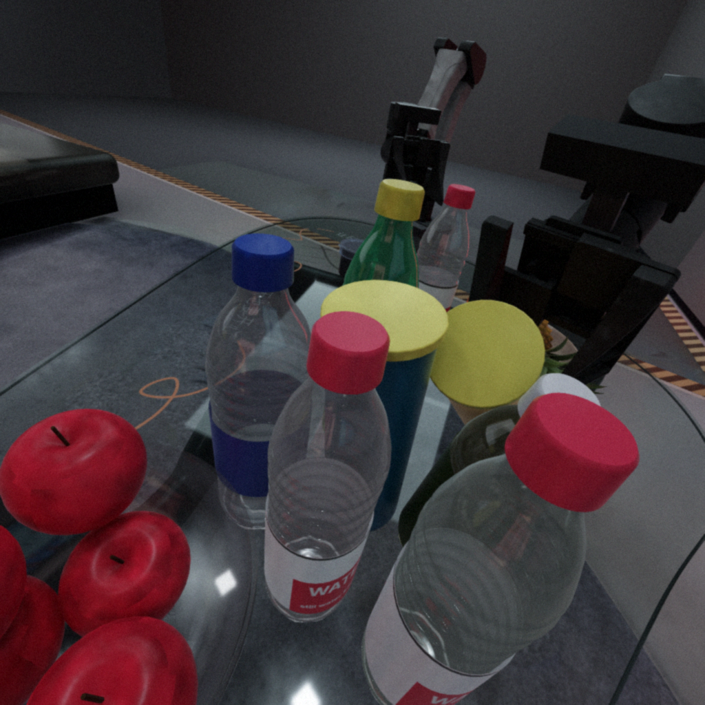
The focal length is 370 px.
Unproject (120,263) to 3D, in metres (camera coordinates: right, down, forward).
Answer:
(-0.865, -0.332, 1.375)

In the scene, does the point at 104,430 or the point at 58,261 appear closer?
the point at 104,430

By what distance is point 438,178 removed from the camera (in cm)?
74.7

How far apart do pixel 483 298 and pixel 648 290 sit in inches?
4.13

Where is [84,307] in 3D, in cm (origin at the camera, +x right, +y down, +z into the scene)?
(-81.7, -13.7, 112.6)

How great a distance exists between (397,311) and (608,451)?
12.4 centimetres

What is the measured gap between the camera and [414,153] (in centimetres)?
75.8

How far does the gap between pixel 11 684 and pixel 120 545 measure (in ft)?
0.212

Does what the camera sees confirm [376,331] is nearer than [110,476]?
Yes

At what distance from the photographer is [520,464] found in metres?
0.113

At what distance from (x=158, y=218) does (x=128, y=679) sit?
2.005 m

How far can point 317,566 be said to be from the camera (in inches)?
7.65

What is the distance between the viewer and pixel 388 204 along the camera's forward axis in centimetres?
24.4

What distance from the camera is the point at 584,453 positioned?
0.327ft

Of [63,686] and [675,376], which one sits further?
[675,376]

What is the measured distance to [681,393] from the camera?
125.4 cm

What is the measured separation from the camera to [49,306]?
110.3cm

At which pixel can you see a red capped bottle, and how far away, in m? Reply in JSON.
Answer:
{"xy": [316, 546], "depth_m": 0.185}

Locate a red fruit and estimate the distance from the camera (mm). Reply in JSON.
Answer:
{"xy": [69, 483], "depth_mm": 184}
